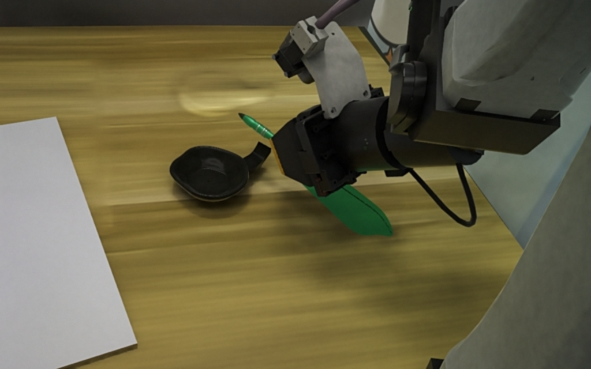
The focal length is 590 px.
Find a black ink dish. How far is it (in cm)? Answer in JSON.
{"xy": [197, 163], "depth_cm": 57.8}
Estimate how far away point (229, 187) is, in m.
0.560
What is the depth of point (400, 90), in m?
0.333
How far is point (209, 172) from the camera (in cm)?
57.6
